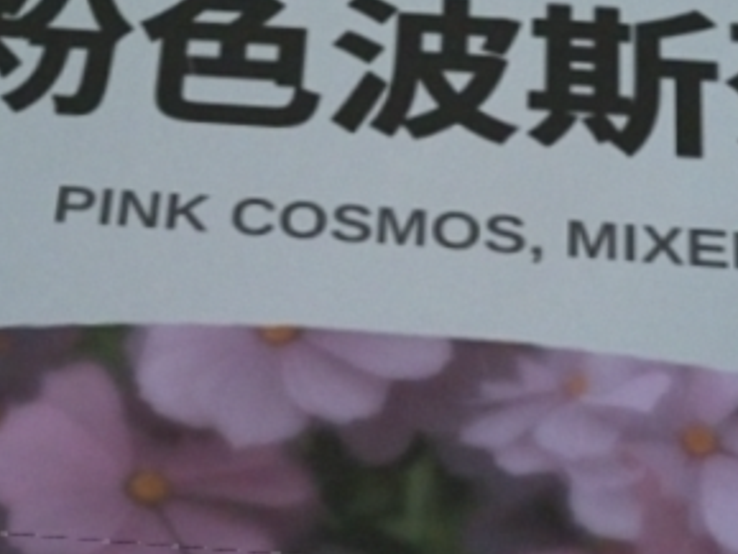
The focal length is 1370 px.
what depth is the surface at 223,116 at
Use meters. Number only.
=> 0.088
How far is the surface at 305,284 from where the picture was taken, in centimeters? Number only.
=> 8.4
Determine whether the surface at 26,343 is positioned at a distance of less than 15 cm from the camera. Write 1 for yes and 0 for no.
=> 1
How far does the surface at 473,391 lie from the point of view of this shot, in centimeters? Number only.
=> 8.2
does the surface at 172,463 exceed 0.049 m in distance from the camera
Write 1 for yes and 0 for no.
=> 1
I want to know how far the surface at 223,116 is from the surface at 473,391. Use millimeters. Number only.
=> 24
